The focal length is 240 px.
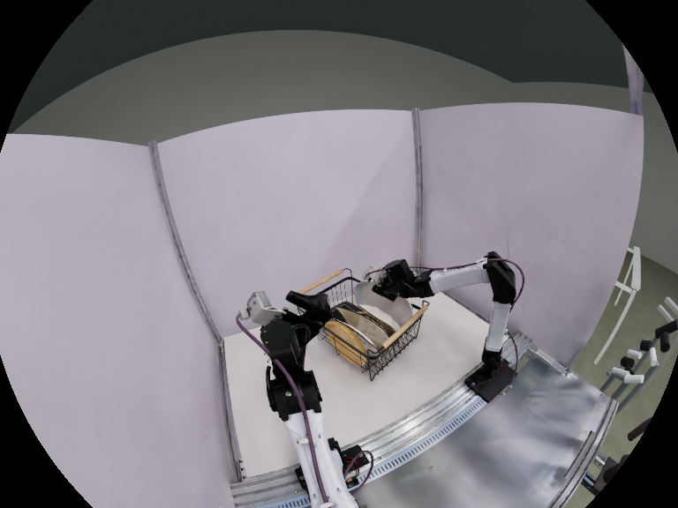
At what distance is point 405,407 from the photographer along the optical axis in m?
0.661

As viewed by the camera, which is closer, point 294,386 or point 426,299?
point 294,386

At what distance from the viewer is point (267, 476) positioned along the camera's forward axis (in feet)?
1.540

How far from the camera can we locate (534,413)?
0.492 metres

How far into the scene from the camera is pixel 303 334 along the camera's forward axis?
1.490 ft

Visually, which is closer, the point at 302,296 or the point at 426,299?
the point at 302,296

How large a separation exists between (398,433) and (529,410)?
0.454 metres

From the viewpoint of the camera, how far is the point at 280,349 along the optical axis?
0.335 metres

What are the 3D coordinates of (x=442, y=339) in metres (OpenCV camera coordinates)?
(0.432, 0.355, 0.910)

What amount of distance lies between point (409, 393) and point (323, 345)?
0.413 m

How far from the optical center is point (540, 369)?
632 mm

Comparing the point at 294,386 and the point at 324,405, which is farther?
the point at 324,405

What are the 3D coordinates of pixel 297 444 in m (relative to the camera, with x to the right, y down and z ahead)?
(-0.060, 0.273, 0.270)

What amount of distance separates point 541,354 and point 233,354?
1.318 m

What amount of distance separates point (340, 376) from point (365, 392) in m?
0.119

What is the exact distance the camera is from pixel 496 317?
22.88 inches

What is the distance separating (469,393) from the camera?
0.651 m
